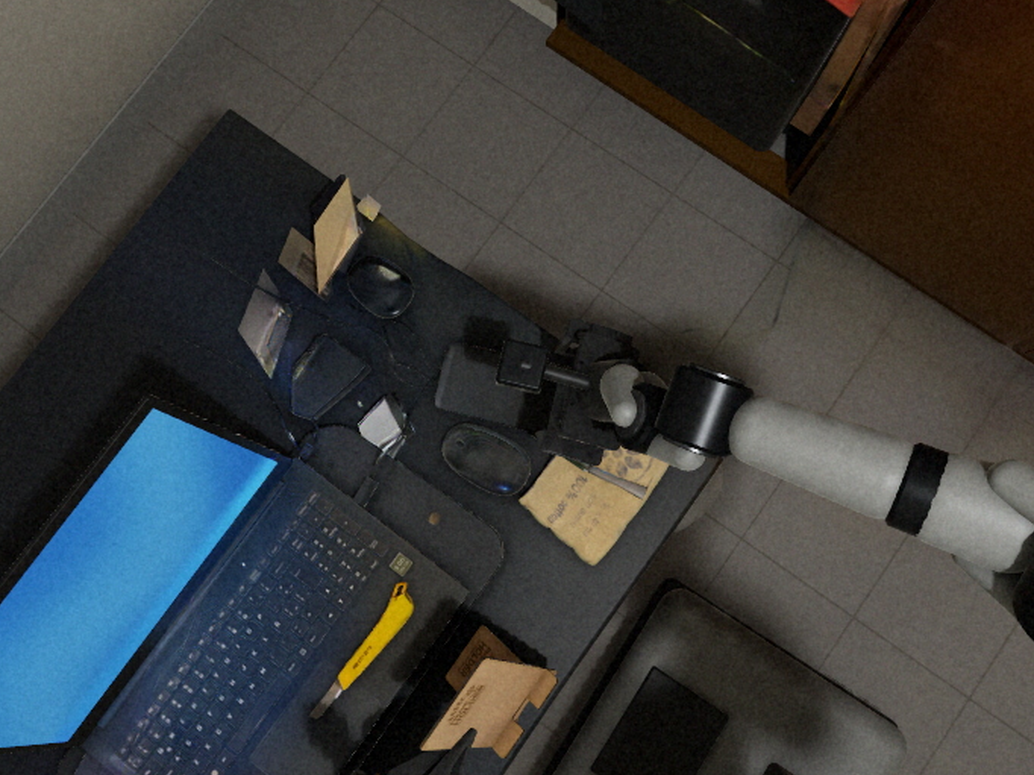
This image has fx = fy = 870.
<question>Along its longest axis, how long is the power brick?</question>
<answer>9.0 cm</answer>
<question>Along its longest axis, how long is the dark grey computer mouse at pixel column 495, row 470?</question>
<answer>10.1 cm</answer>
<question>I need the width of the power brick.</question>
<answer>5.3 cm</answer>
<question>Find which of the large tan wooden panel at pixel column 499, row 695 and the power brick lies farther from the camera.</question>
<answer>the power brick</answer>
